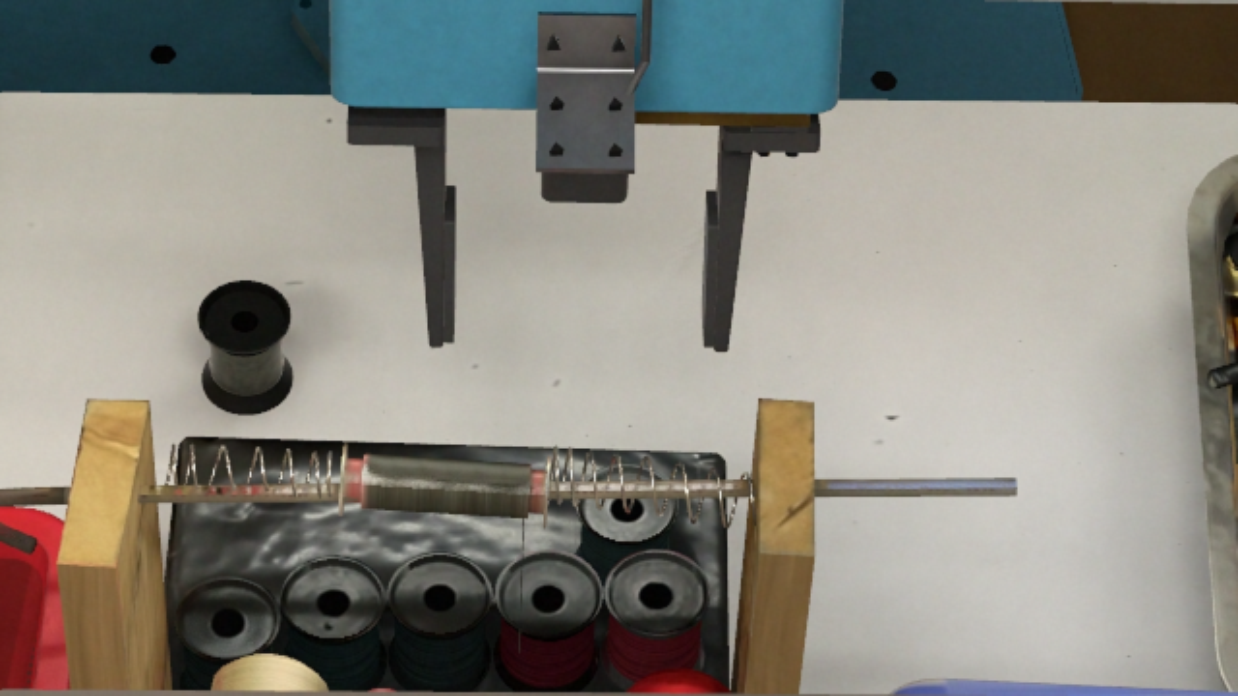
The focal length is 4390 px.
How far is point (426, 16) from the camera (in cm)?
120.8
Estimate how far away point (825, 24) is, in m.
1.211
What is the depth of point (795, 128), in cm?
123.3
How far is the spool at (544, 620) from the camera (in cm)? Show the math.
Real size ≈ 2.8 cm
Opposite edges: (501, 619), (595, 622)
Apparent size = √((595 - 501)² + (622 - 619)²) = 94 px
Depth = focal length · real size / apparent size = 4390 · 2.8 / 94 = 130.8 cm
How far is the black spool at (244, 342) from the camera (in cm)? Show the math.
Real size ≈ 4.6 cm
Opposite edges: (241, 280), (249, 415)
Apparent size = √((249 - 241)² + (415 - 280)²) = 135 px
Depth = focal length · real size / apparent size = 4390 · 4.6 / 135 = 149.6 cm
